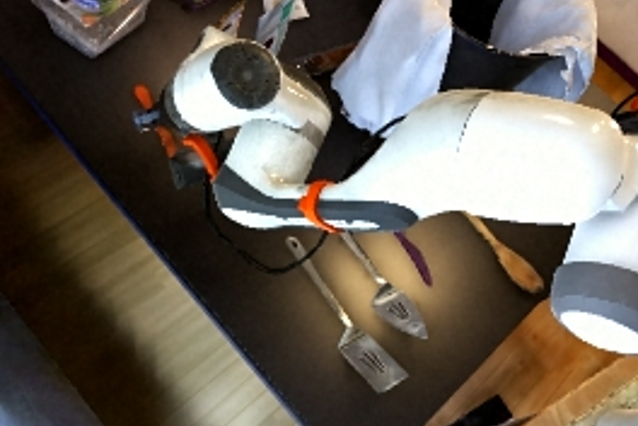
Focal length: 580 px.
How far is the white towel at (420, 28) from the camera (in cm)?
85.5
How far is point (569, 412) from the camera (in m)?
0.903
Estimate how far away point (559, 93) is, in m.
0.938
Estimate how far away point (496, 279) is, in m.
0.964
